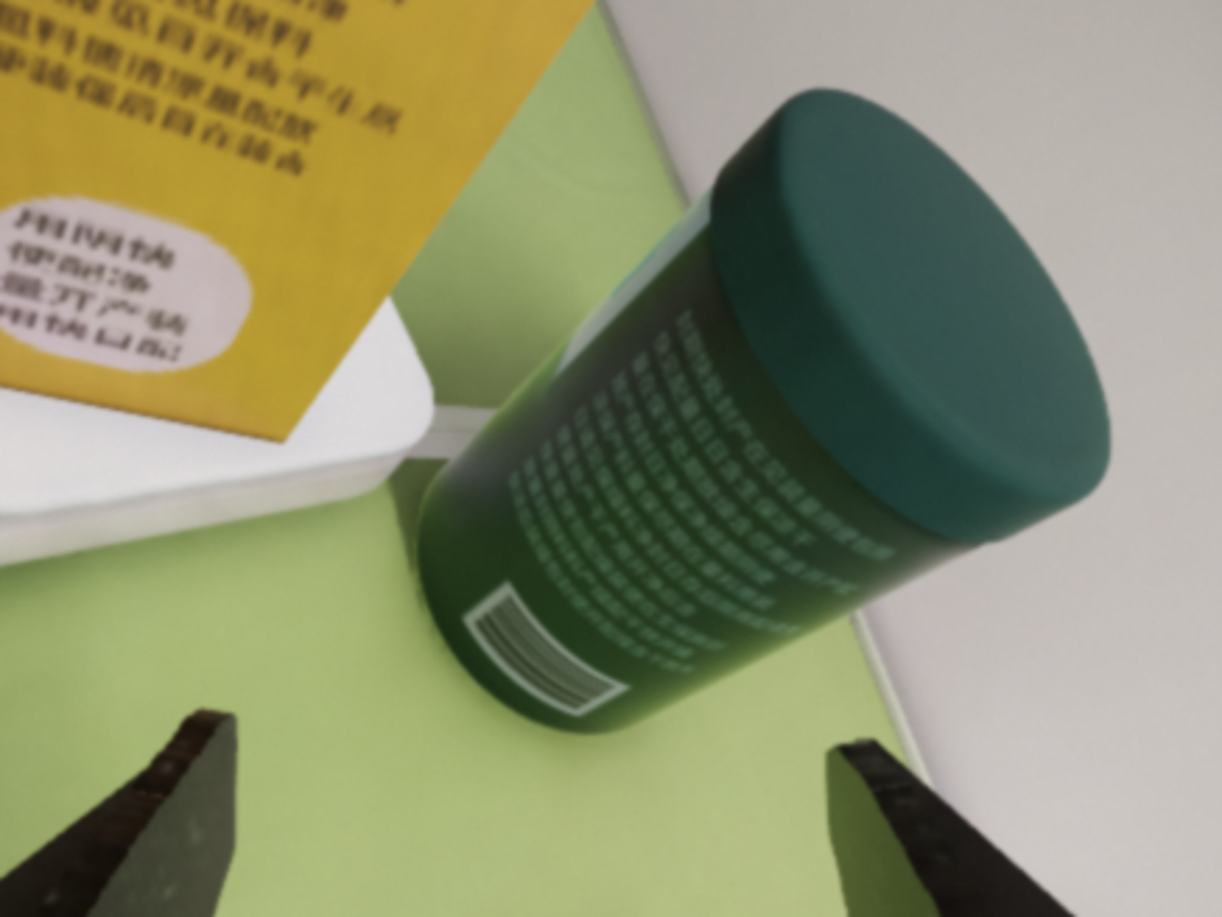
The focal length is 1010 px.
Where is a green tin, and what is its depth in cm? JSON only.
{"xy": [574, 549], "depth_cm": 24.2}
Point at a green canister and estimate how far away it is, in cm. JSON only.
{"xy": [899, 353], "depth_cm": 18.3}
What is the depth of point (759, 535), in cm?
21.3
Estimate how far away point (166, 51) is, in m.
0.150
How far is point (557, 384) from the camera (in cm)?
24.5
